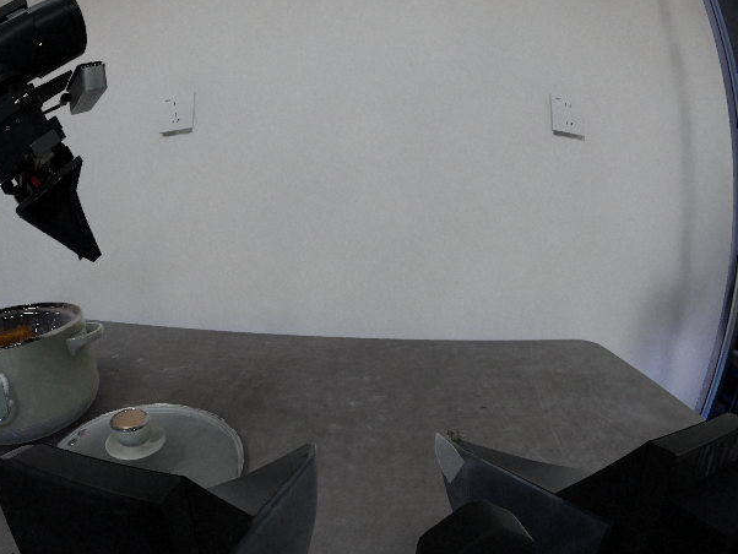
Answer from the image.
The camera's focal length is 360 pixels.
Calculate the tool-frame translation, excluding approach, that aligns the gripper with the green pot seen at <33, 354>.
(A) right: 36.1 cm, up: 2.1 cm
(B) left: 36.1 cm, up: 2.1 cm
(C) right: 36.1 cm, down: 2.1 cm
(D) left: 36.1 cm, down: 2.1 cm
D
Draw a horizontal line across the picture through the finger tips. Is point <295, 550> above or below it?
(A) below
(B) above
A
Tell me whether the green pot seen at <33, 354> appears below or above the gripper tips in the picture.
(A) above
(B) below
A
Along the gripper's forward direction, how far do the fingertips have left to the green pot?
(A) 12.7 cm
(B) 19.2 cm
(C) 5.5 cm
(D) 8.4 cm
B
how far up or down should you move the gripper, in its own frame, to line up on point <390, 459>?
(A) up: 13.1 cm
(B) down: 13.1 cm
B
